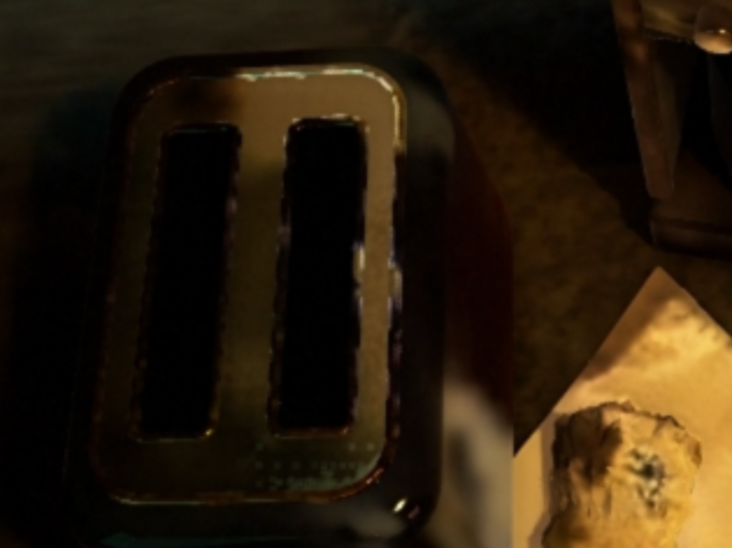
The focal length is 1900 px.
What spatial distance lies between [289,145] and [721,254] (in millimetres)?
249

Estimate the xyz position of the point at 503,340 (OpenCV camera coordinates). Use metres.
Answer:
(0.067, 0.033, 0.934)

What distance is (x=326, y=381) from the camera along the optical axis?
2.589 ft

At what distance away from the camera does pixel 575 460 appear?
35.51 inches

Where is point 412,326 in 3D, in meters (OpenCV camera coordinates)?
(0.019, 0.022, 0.796)

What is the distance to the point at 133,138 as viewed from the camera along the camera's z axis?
2.798ft

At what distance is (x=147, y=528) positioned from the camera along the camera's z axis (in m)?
0.78

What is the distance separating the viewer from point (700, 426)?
0.94m

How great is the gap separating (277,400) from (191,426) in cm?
3.7

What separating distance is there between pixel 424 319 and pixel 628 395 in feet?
0.62

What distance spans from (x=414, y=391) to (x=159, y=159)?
0.16 metres

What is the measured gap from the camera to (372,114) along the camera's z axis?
83.5 centimetres

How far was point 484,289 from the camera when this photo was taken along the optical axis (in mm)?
898

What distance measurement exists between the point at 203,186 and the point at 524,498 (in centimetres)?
23.2

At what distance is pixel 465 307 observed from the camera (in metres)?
0.85

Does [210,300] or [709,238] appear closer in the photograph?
[210,300]

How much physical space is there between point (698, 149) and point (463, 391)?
0.664ft

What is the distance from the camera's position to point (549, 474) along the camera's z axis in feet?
3.06

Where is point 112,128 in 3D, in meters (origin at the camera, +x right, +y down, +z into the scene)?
(-0.112, -0.065, 0.868)
